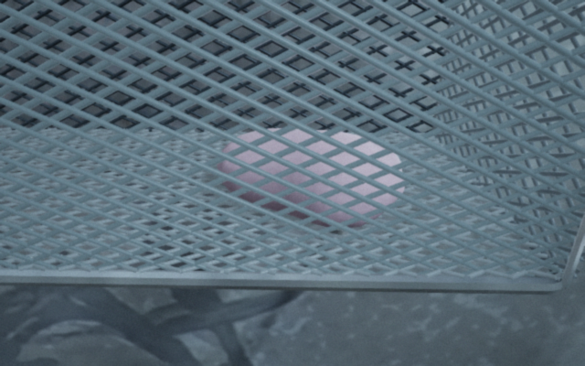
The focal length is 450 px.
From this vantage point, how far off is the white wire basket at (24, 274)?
The range from the camera to the white wire basket at (24, 274) is 0.112 meters.

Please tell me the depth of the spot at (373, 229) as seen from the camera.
The range from the camera to the spot at (373, 229) is 0.105 meters.

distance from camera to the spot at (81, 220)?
The spot at (81, 220) has a depth from the camera of 0.105 meters.

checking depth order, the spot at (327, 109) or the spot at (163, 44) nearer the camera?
From the camera's viewpoint, the closer of the spot at (327, 109) and the spot at (163, 44) is the spot at (327, 109).

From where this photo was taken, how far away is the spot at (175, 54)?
The camera is separated from the spot at (175, 54) by 0.084 meters.

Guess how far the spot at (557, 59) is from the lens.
The spot at (557, 59) is at a depth of 0.083 meters.

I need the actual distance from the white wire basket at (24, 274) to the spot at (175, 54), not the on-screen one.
The vector from the white wire basket at (24, 274) to the spot at (175, 54) has a length of 0.070 meters.

